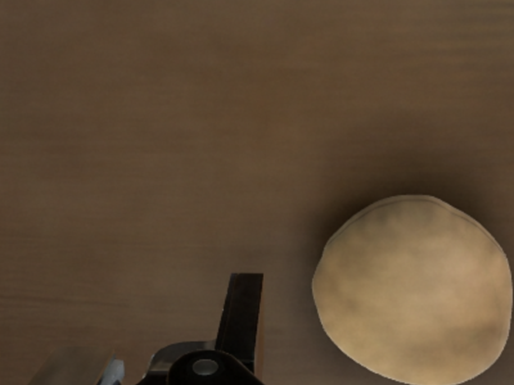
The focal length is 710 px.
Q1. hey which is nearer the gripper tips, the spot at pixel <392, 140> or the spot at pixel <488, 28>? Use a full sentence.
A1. If you compare the spot at pixel <392, 140> and the spot at pixel <488, 28>, the one nearest the gripper jaws is the spot at pixel <392, 140>.

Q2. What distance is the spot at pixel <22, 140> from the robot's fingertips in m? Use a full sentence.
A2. Measured from the fingertips, the spot at pixel <22, 140> is 0.11 m away.

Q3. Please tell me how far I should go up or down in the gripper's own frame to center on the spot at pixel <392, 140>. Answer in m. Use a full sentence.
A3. In the gripper's own frame, the vertical correction needed to align with the spot at pixel <392, 140> is 0.03 m up.

